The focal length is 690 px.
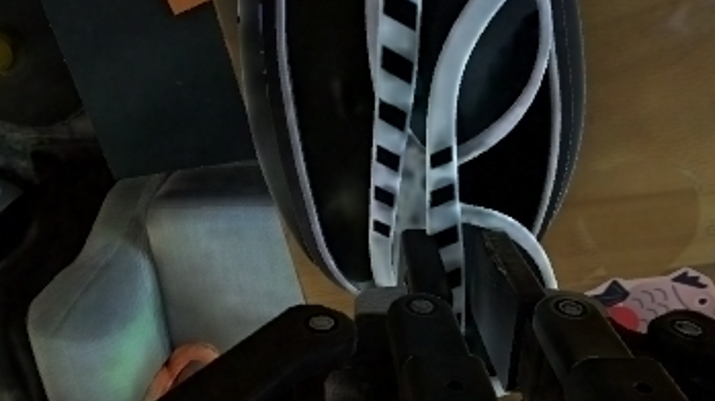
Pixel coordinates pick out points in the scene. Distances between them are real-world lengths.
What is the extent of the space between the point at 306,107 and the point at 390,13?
104mm

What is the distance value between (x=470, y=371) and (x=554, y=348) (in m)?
0.024

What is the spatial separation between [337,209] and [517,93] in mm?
121

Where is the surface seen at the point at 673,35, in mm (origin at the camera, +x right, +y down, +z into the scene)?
(113, -59, 256)

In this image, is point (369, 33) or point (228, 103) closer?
point (369, 33)

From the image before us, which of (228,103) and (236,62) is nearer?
(236,62)

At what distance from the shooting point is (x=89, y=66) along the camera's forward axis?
0.868 meters

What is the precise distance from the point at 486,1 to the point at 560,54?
5.7cm

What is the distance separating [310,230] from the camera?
22.2 centimetres

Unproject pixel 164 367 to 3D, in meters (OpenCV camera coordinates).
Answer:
(-0.293, 0.253, 1.025)

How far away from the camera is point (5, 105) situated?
1.318 m

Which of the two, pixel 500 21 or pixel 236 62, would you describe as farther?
pixel 236 62

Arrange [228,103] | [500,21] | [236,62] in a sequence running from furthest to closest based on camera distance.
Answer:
[228,103], [236,62], [500,21]

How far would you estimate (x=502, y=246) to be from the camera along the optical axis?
157 mm

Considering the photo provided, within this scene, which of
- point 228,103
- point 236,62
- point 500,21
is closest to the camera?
point 500,21

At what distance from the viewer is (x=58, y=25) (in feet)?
2.774

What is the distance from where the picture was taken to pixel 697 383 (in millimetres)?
117

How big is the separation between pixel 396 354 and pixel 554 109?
0.380 feet

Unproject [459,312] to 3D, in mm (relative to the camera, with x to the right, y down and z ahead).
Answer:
(25, 27, 168)

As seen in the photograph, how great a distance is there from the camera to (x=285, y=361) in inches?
4.19

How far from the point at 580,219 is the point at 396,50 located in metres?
0.168

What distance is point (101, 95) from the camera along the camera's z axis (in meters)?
0.885

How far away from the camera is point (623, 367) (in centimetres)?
10.1
